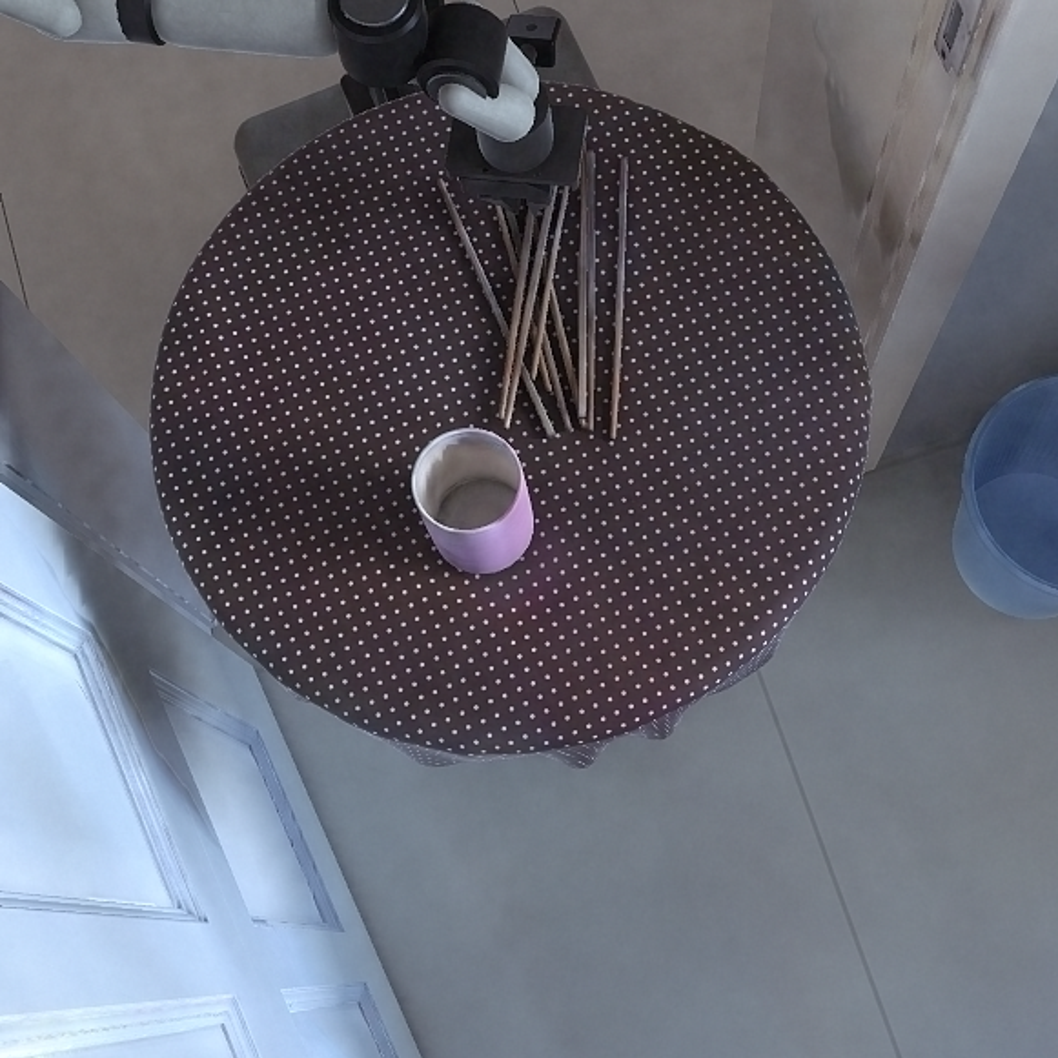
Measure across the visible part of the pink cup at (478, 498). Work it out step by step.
Physical size ≈ 7.9 cm
Opposite edges: (422, 518), (526, 483)
Size in pixels = √((526 - 422)² + (518 - 483)²) = 110 px
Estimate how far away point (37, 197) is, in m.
2.06
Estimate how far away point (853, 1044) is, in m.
1.72
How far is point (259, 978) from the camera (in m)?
1.19
